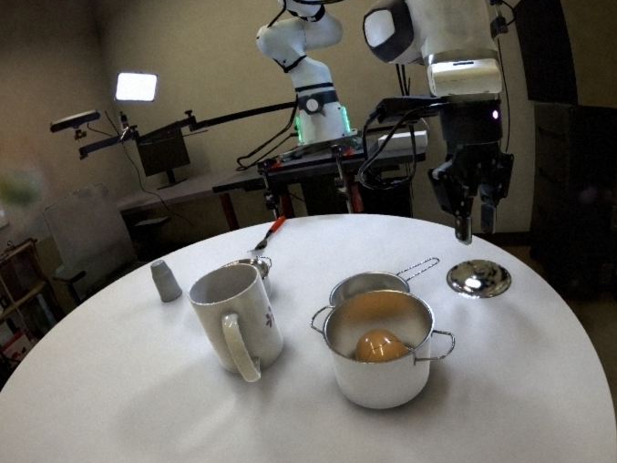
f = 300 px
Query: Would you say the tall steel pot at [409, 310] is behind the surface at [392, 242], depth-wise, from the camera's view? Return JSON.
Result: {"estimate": false}
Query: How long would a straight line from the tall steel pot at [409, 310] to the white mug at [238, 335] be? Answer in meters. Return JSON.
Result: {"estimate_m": 0.161}
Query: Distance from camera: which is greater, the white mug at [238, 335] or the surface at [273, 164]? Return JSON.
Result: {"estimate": "surface at [273, 164]"}
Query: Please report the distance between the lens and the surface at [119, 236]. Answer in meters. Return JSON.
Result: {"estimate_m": 1.514}
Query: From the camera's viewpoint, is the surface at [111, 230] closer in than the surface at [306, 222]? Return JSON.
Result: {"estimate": false}
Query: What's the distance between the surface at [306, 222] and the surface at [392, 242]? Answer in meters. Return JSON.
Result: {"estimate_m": 0.250}
